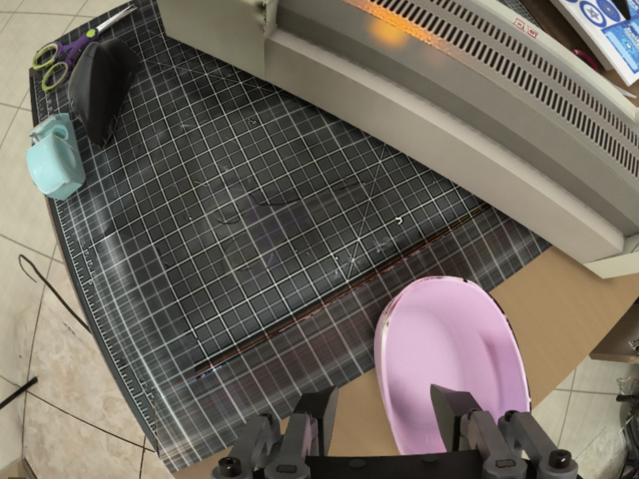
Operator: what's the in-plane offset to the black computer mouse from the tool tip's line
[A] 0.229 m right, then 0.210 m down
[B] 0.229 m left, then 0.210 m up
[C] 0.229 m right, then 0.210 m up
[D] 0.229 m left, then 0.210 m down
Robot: B
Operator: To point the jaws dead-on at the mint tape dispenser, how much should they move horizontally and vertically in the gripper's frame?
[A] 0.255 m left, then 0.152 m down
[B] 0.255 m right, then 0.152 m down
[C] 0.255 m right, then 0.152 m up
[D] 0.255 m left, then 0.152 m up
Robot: D
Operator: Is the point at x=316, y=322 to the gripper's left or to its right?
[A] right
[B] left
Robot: B
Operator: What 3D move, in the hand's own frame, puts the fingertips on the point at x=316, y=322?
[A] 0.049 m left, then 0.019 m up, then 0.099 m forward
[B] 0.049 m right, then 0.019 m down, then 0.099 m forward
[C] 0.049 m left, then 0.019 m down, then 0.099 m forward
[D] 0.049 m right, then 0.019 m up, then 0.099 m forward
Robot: A
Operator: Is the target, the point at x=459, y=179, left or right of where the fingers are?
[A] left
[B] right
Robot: B
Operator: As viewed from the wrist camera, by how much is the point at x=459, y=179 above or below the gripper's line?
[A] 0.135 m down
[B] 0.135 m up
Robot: B
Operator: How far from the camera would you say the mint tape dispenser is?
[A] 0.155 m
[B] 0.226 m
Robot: B
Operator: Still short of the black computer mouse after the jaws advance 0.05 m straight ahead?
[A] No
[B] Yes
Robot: A
